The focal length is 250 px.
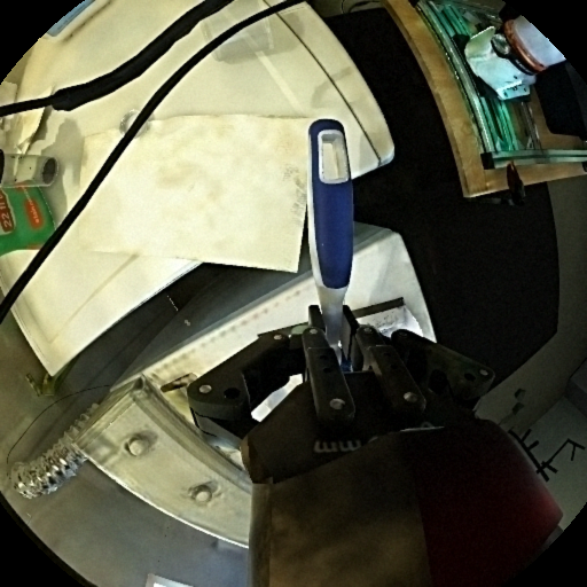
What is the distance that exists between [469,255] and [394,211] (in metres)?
0.598

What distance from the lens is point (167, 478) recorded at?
352 mm

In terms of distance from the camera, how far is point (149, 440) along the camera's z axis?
34.9 centimetres

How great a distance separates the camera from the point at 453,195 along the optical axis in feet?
3.776

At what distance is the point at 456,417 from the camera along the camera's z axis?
0.218ft

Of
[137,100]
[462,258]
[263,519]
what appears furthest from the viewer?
[462,258]

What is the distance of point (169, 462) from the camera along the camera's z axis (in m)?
0.362

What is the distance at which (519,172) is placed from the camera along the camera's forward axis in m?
0.402

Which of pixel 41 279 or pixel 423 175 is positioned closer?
pixel 41 279

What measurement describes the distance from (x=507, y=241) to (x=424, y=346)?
6.029 feet

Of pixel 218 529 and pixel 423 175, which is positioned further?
pixel 423 175

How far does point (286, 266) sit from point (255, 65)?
21.9 centimetres

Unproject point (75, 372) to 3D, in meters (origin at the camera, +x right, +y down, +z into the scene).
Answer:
(-0.723, 0.260, 0.567)

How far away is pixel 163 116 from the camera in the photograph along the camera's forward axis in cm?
19.0

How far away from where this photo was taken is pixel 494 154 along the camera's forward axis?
36.2cm

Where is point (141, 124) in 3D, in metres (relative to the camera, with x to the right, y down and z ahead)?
(-0.055, -0.061, 0.063)

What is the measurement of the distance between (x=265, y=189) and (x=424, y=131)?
4.499 feet
